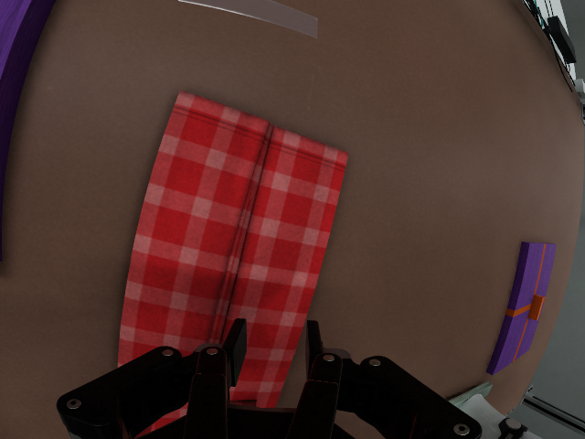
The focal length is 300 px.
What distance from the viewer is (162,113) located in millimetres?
210

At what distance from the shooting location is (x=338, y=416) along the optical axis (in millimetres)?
327

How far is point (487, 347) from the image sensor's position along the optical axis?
47.3 cm

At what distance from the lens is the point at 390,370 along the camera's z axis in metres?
0.10

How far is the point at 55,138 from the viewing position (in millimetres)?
176

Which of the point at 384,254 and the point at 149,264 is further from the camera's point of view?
the point at 384,254

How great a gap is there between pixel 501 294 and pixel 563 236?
0.45 m

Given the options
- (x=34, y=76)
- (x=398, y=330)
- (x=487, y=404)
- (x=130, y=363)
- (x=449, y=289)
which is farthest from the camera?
(x=487, y=404)

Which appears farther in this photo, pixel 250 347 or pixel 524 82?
pixel 524 82

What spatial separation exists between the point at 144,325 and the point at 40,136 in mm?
179

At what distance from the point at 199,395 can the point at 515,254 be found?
0.61 m

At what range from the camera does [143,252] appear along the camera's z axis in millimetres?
209

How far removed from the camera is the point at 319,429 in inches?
2.63

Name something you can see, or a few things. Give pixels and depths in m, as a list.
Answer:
- lid (514, 327): 0.479 m

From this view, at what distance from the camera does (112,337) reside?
21.2 centimetres

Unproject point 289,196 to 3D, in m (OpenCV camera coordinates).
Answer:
(-0.003, -0.020, 0.252)

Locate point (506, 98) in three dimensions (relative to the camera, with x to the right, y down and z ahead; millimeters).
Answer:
(385, -217, 403)

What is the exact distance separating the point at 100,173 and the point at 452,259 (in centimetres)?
42.4
